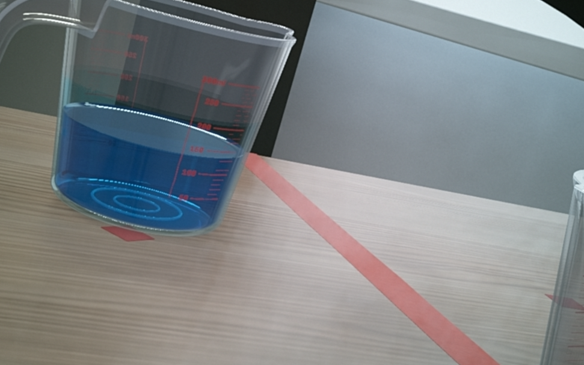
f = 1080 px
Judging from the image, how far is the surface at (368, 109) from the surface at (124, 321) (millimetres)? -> 1630 mm
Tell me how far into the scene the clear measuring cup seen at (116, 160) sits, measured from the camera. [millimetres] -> 409 mm
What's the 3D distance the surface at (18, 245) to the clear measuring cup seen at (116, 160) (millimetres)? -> 55 mm
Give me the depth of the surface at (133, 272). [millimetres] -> 378 mm
